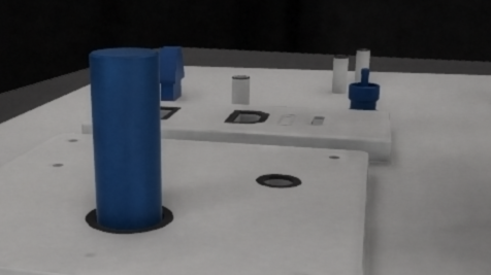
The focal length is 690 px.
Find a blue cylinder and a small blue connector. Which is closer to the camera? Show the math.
Blue cylinder: at (116, 141), depth ≈ 15.6 cm
Small blue connector: at (366, 97), depth ≈ 30.0 cm
Depths: 15.6 < 30.0
Answer: blue cylinder
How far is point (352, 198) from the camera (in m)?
0.181
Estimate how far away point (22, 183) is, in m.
0.196
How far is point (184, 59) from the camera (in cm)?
55.1
